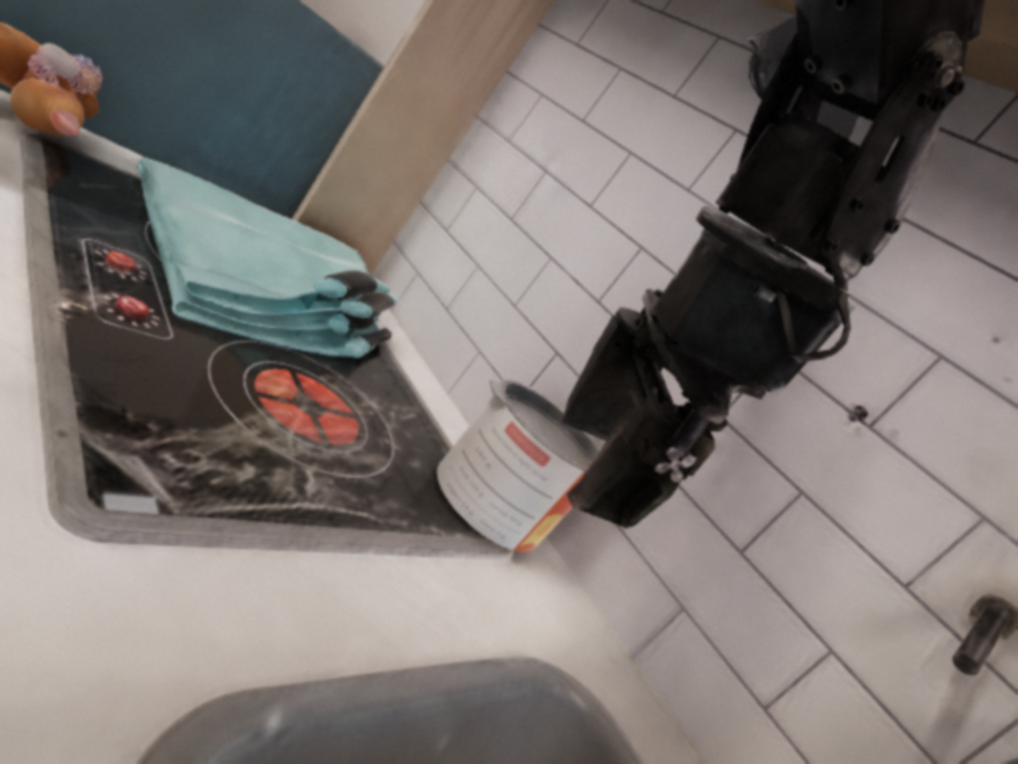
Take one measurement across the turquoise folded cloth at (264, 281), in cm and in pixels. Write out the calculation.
Physical size ≈ 13.6 cm
Endpoints: (152, 231), (389, 338)
Apparent size = √((389 - 152)² + (338 - 231)²) = 260 px
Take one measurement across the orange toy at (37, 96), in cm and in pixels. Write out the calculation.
Physical size ≈ 4.4 cm
Endpoints: (25, 125), (58, 46)
Apparent size = √((58 - 25)² + (125 - 46)²) = 86 px
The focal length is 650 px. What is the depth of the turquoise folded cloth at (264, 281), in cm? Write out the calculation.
Depth = focal length · physical size / apparent size = 650 · 13.6 / 260 = 34.0 cm
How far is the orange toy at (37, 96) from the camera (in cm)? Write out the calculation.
Depth = focal length · physical size / apparent size = 650 · 4.4 / 86 = 33.3 cm
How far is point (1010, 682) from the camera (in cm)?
21.9
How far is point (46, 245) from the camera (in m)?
0.266
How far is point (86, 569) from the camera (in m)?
0.169
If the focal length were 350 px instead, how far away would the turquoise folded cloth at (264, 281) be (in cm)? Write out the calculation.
Depth = focal length · physical size / apparent size = 350 · 13.6 / 260 = 18.3 cm
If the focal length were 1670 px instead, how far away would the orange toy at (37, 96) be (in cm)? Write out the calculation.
Depth = focal length · physical size / apparent size = 1670 · 4.4 / 86 = 85.4 cm
